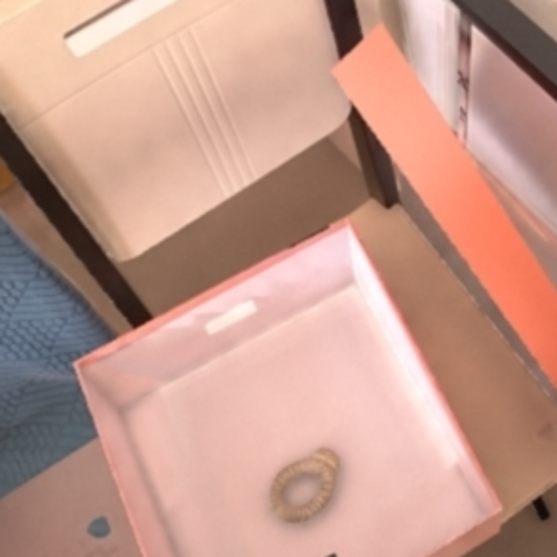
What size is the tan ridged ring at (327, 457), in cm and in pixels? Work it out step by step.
Real size ≈ 7.0 cm
Opposite edges: (272, 506), (336, 472)
Size in the image = √((336 - 272)² + (506 - 472)²) = 72 px
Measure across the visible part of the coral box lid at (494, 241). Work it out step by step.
Real size ≈ 4.0 cm
Opposite edges: (466, 260), (515, 228)
Size in the image = √((515 - 466)² + (260 - 228)²) = 59 px
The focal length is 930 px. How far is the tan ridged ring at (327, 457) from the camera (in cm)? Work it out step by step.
Depth = focal length × real size / size in the image = 930 × 7.0 / 72 = 90.4 cm
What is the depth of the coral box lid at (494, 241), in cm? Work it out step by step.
Depth = focal length × real size / size in the image = 930 × 4.0 / 59 = 63.1 cm
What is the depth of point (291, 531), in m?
0.925
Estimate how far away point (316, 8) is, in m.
0.878
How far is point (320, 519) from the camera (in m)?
0.929
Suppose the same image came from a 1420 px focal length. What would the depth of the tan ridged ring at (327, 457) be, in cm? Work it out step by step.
Depth = focal length × real size / size in the image = 1420 × 7.0 / 72 = 138.1 cm
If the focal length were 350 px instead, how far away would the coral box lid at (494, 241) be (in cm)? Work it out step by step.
Depth = focal length × real size / size in the image = 350 × 4.0 / 59 = 23.7 cm
